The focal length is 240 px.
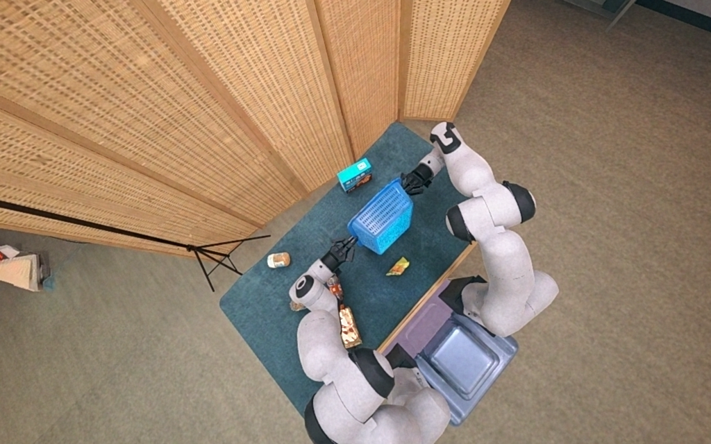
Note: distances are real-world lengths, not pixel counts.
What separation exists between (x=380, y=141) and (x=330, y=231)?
595 mm

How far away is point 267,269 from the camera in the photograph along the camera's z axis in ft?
4.006

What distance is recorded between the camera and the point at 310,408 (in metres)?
0.500

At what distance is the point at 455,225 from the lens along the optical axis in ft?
2.126

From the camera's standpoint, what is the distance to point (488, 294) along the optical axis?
0.733m

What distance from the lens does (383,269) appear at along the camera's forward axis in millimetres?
1153

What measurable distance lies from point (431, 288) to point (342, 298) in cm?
42.0

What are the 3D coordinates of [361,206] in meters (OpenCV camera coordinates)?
(0.031, -0.083, 1.257)

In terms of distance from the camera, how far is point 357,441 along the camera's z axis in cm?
48.5

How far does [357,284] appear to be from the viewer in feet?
3.765

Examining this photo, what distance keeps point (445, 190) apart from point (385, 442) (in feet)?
3.457

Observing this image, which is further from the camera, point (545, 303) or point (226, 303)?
point (226, 303)

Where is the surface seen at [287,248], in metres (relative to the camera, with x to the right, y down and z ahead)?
(-0.356, 0.137, 1.241)

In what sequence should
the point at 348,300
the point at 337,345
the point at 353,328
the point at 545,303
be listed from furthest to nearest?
the point at 348,300
the point at 353,328
the point at 545,303
the point at 337,345

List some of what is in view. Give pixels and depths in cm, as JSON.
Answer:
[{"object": "blue basket", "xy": [379, 237], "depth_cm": 84.6}]

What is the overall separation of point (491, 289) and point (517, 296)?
6.8 centimetres

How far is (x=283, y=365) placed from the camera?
108.7cm

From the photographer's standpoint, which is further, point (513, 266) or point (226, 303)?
point (226, 303)
